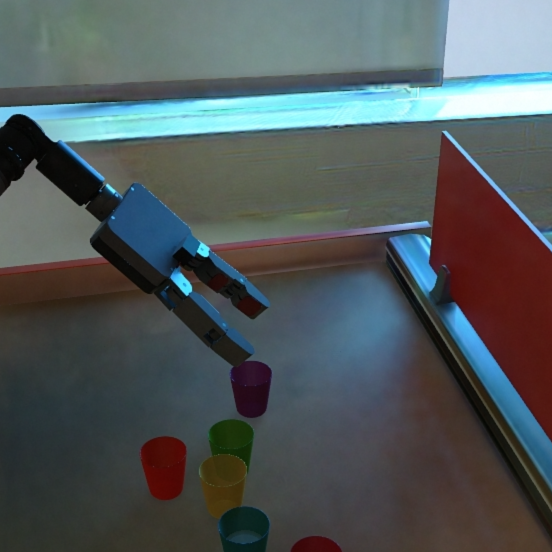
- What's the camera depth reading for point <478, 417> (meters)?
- 1.84 m
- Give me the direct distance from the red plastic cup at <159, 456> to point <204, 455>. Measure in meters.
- 0.10 m
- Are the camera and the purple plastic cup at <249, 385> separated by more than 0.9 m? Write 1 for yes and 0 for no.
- 1
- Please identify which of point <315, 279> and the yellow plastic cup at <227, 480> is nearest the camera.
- The yellow plastic cup at <227, 480>
